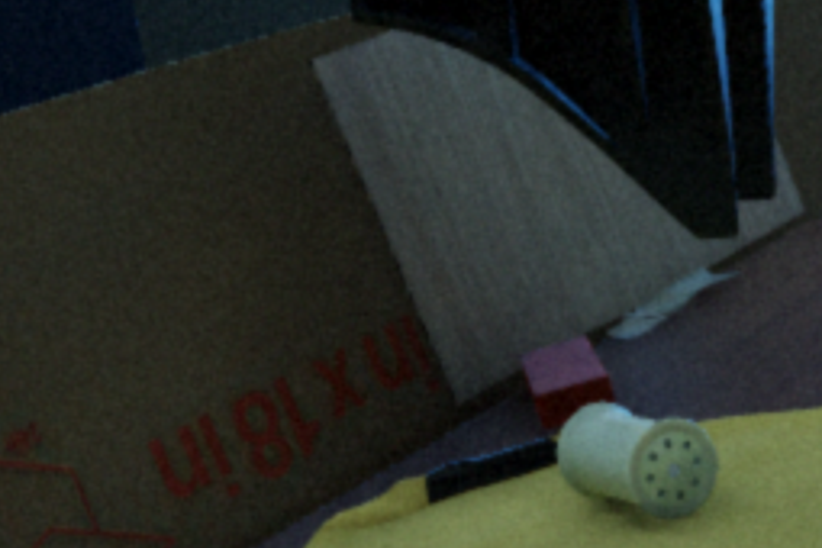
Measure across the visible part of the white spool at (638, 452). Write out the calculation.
True span ≈ 2.4 cm
Edge pixels: (628, 499), (646, 419)
Span in pixels = √((646 - 628)² + (499 - 419)²) = 82 px
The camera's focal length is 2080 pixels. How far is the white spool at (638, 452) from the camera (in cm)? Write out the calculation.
Depth = focal length × true span / span in pixels = 2080 × 2.4 / 82 = 60.9 cm
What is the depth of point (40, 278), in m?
0.678
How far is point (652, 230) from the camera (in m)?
0.944
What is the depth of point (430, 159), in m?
0.836
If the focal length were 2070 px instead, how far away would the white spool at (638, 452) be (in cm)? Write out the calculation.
Depth = focal length × true span / span in pixels = 2070 × 2.4 / 82 = 60.6 cm
